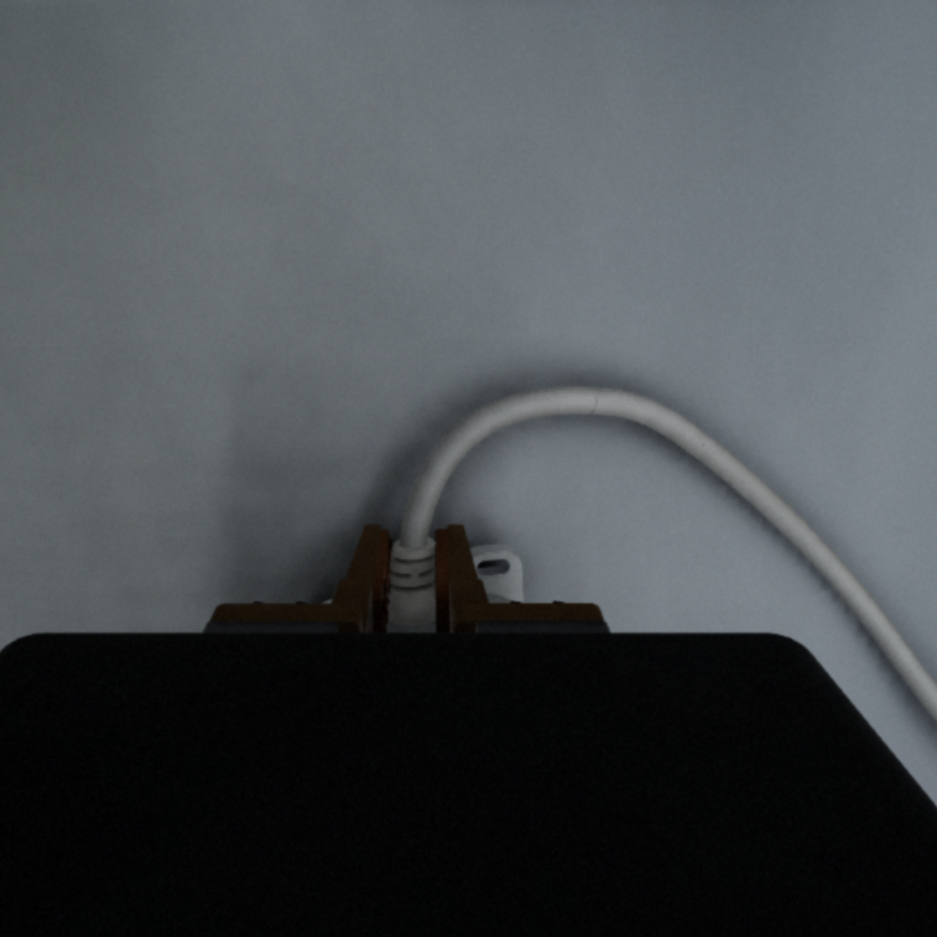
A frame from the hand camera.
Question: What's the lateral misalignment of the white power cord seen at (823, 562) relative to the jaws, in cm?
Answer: Right by 11.9 centimetres

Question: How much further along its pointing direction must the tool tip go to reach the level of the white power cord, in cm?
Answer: About 2.0 centimetres

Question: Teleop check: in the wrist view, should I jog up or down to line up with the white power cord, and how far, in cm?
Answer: Down by 1.5 centimetres

